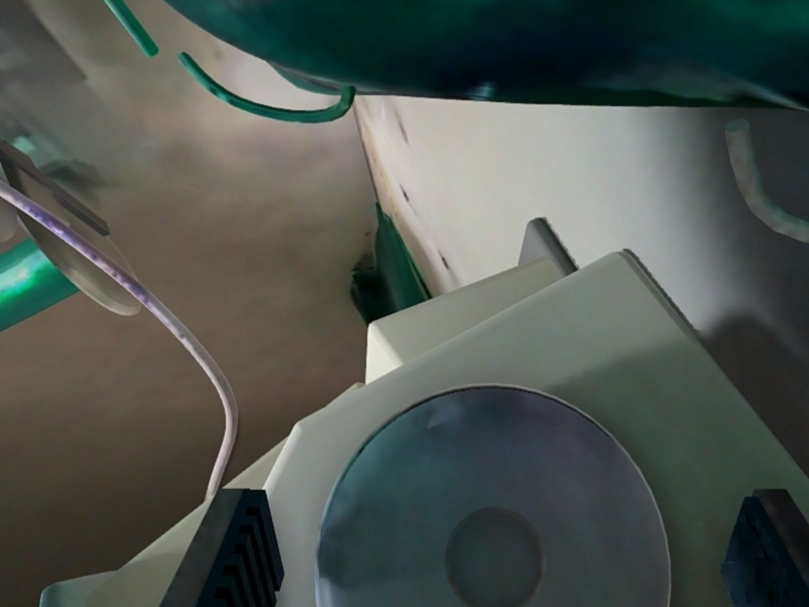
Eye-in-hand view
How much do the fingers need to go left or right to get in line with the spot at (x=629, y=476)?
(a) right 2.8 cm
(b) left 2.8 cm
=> a
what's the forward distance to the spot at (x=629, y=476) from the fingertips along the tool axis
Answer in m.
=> 0.014 m
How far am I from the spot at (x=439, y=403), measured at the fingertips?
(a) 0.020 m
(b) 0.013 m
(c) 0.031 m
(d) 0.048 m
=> c
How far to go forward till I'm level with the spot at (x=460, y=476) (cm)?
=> 1.2 cm
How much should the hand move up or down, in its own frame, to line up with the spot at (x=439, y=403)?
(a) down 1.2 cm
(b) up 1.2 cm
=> b
